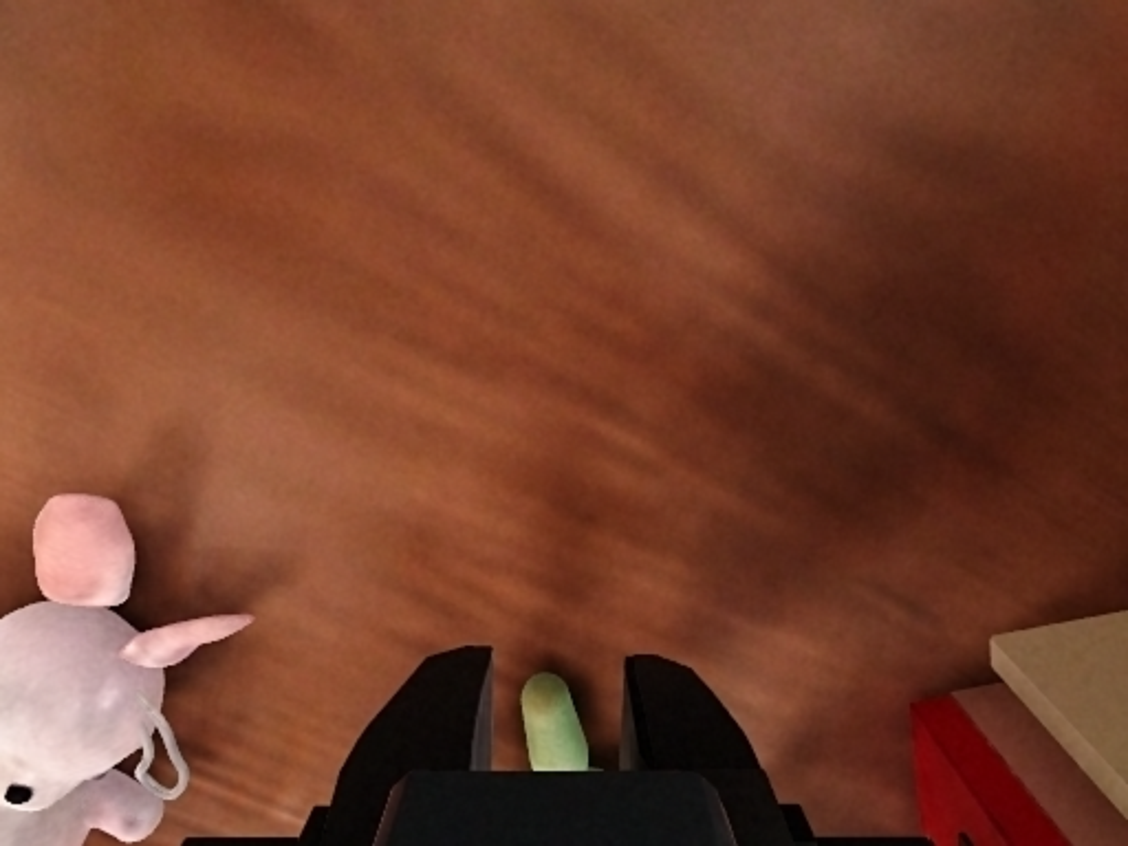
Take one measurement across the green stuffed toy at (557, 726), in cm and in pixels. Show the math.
Physical size ≈ 1.2 cm
Edges: (526, 741), (578, 718)
Apparent size = √((578 - 526)² + (741 - 718)²) = 57 px
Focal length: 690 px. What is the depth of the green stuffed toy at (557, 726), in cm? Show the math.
Depth = focal length × physical size / apparent size = 690 × 1.2 / 57 = 14.5 cm
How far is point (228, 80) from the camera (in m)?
0.12
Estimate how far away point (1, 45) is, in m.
0.11
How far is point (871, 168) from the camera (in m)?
0.12
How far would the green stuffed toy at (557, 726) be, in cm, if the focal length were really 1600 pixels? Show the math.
Depth = focal length × physical size / apparent size = 1600 × 1.2 / 57 = 33.7 cm
